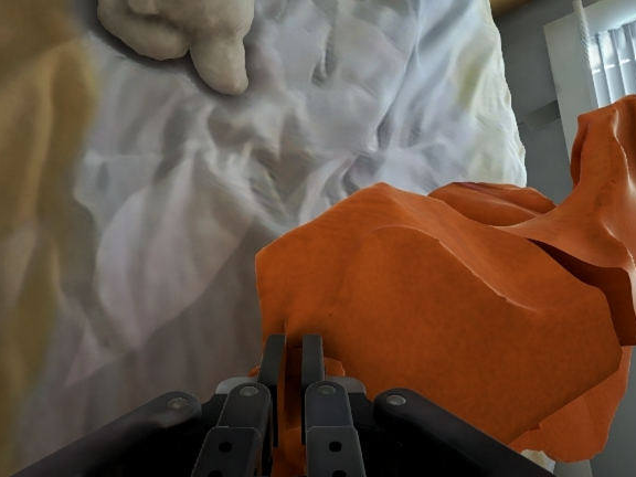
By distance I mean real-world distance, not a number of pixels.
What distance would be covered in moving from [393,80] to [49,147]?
33.7cm

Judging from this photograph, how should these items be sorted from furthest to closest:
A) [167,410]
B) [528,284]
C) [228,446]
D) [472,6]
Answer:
1. [472,6]
2. [528,284]
3. [167,410]
4. [228,446]

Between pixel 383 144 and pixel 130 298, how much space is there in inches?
11.67

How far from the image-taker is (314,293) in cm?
19.4

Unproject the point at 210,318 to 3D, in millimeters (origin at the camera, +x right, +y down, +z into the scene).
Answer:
(-77, 57, 350)

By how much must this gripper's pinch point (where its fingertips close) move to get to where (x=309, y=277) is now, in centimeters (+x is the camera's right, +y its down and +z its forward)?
(0.5, -2.9, 1.6)

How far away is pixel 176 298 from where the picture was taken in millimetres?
337

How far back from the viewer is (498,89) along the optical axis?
0.700 metres

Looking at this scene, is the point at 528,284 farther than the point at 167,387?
No

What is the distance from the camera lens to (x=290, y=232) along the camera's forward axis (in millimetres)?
219

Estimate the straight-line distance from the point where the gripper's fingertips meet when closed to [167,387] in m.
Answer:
0.172

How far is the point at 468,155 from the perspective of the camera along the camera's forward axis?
0.595 m

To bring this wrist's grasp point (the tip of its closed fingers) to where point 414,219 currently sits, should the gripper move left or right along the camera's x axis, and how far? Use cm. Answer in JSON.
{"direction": "right", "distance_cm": 5.2}

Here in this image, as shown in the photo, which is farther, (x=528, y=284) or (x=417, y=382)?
(x=528, y=284)

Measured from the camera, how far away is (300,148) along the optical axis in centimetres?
40.7

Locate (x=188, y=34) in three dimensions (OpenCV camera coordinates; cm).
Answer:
(-9.0, -14.1, 34.2)

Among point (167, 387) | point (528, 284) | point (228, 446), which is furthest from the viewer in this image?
point (167, 387)

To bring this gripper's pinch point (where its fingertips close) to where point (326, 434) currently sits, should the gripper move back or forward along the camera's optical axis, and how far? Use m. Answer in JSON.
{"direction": "back", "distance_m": 0.072}

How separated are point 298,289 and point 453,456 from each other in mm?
96

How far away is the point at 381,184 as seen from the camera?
0.252 m

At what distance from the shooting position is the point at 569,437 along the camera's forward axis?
421 mm

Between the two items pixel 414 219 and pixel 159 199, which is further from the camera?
pixel 159 199

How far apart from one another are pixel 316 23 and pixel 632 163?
28.3 cm

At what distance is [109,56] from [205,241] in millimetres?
135

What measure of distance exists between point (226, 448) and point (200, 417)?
0.028 metres

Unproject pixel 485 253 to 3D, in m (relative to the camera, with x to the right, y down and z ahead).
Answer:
(0.077, 0.007, 0.229)

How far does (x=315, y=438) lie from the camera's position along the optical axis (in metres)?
0.110
